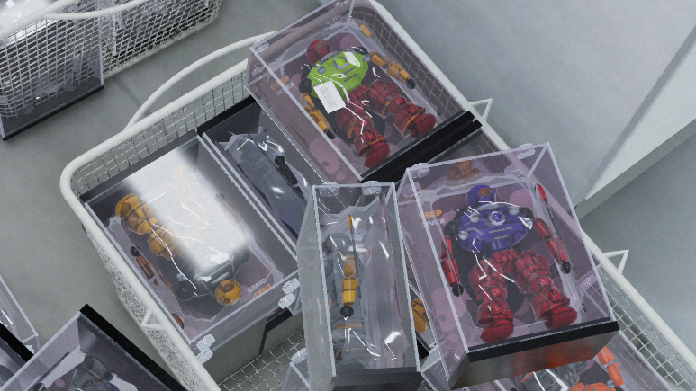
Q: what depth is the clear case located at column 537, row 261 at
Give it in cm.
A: It's about 69.4 centimetres away.
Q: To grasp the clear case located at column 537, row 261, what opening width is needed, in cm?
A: It measures about 9.4 centimetres.
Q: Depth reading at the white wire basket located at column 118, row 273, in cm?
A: Maybe 79.3 centimetres.
